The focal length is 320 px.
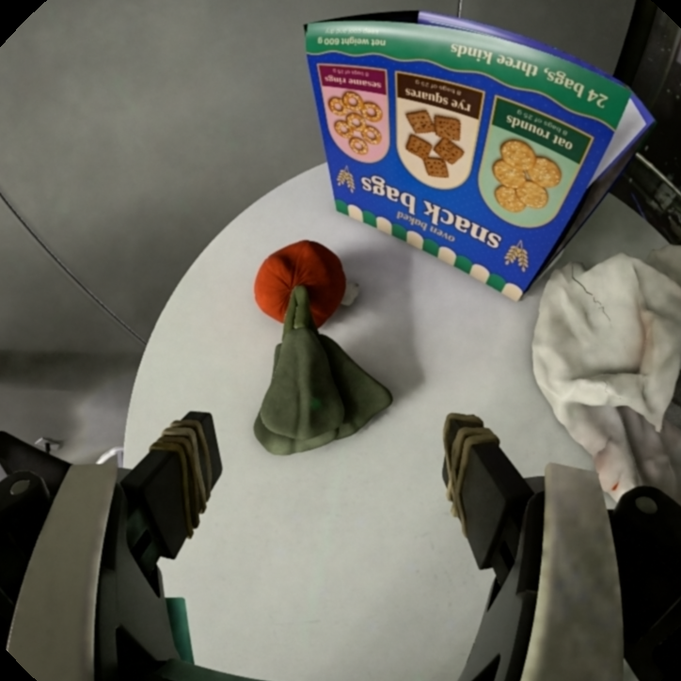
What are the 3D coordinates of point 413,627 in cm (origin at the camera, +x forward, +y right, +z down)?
(16.7, 5.4, 22.0)

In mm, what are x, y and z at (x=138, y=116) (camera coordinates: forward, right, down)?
(365, -345, -381)

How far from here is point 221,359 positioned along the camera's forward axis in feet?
0.921

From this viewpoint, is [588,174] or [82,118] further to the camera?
[82,118]

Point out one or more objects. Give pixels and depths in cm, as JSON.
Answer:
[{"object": "blue box", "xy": [512, 129], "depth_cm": 15.3}, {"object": "green plush toy", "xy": [308, 414], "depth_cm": 21.1}]

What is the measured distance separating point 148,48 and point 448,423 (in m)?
0.615

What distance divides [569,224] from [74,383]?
123.1cm

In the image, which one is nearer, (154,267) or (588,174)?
(588,174)

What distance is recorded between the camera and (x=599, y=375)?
21.3cm

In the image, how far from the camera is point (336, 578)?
19.1cm

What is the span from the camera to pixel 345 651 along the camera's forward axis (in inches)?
6.30

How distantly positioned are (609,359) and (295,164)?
2.192ft

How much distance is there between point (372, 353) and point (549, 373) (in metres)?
0.167

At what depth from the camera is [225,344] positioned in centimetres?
28.8

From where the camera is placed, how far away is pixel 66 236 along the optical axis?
0.445 metres

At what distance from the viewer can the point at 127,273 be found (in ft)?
1.993

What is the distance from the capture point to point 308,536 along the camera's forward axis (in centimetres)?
20.8

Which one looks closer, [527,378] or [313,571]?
[313,571]
